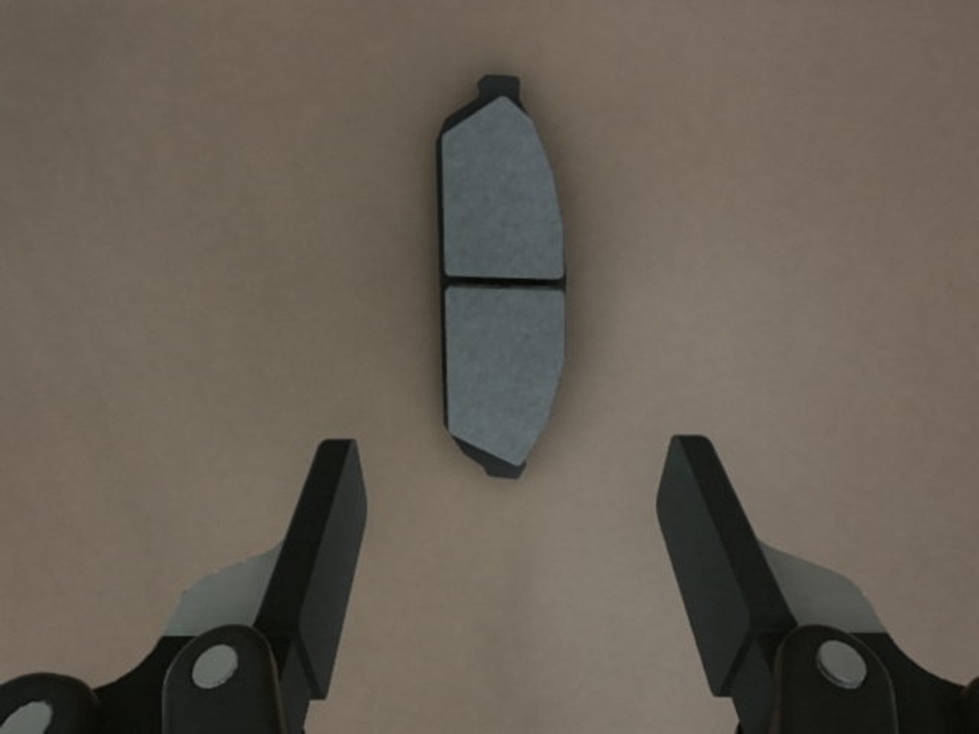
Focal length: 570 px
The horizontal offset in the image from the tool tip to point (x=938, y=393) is 13.5 cm right.
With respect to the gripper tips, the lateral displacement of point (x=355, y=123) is 4.3 cm left.
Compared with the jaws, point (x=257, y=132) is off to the left.
